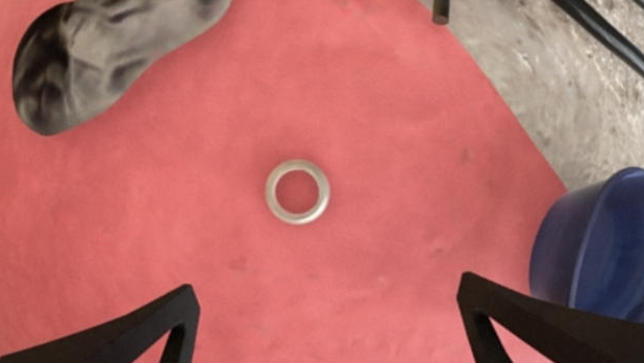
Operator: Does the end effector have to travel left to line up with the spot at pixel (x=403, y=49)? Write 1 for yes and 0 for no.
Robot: 0
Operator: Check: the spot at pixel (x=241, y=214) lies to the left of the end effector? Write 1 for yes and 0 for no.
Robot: 1
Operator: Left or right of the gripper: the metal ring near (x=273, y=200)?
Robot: left
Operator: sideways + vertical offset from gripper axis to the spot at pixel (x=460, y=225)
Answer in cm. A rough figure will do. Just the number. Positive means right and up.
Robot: [9, -2]
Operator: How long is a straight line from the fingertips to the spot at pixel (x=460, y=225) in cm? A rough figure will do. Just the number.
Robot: 12
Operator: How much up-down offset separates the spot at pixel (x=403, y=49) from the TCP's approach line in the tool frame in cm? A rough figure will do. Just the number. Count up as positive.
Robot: 9
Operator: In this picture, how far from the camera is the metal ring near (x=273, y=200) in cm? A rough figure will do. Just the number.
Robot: 16
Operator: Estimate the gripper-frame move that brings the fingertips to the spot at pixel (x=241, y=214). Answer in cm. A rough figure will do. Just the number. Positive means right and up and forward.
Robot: [-5, -1, 8]
